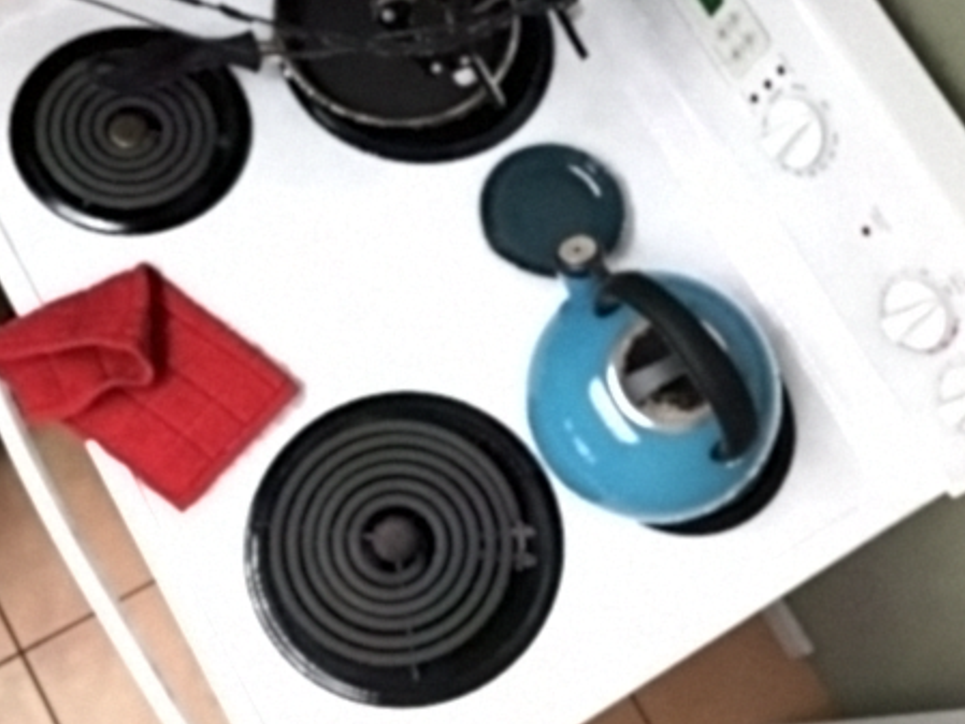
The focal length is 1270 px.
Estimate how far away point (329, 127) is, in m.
1.086
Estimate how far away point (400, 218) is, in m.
1.075
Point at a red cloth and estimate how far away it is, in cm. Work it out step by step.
Pixel: (142, 329)
Edges: (42, 305), (234, 461)
Size in the image = √((234 - 42)² + (461 - 305)²) = 247 px
Actual size ≈ 18.7 cm
Depth = focal length · actual size / size in the image = 1270 · 18.7 / 247 = 96.1 cm
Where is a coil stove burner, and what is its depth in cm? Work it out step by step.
Pixel: (501, 486)
Edges: (368, 661), (416, 421)
Size in the image = √((416 - 368)² + (661 - 421)²) = 245 px
Actual size ≈ 18.9 cm
Depth = focal length · actual size / size in the image = 1270 · 18.9 / 245 = 98.0 cm
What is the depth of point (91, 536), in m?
1.825
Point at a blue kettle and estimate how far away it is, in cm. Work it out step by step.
Pixel: (639, 486)
Edges: (530, 349), (772, 440)
Size in the image = √((772 - 530)² + (440 - 349)²) = 259 px
Actual size ≈ 19.7 cm
Depth = focal length · actual size / size in the image = 1270 · 19.7 / 259 = 96.6 cm
